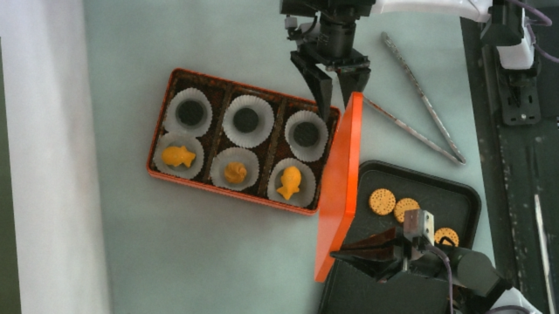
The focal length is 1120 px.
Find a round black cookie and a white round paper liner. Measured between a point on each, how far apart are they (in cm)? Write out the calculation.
Round black cookie: at (195, 115), depth ≈ 205.2 cm
White round paper liner: at (220, 165), depth ≈ 205.3 cm
Difference in the image plane ≈ 10.3 cm
Depth difference = 205.3 - 205.2 = 0.1 cm
Distance = sqrt(difference in the image plane^2 + depth difference^2) = sqrt(10.3^2 + 0.1^2) = 10.3 cm
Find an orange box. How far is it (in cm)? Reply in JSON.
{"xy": [274, 203], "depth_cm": 200.0}
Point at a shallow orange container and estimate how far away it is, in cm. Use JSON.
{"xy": [334, 212], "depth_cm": 169.5}
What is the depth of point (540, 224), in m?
2.071
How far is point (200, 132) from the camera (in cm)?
205.4
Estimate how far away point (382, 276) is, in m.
1.712
